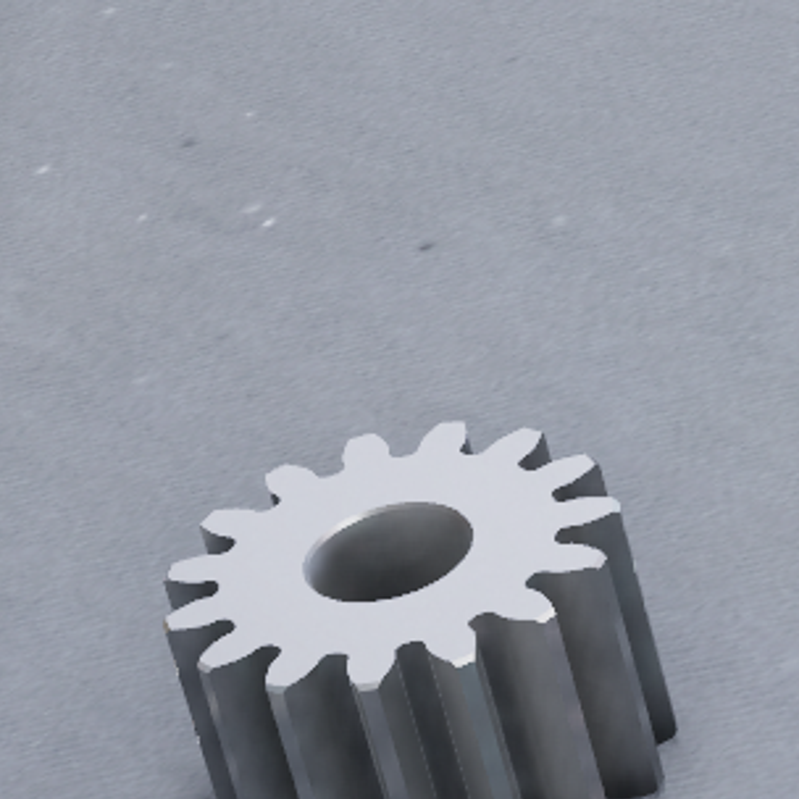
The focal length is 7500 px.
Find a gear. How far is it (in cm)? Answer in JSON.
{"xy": [342, 668], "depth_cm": 66.5}
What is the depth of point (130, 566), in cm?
73.2
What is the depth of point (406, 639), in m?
0.664
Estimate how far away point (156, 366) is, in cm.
76.3
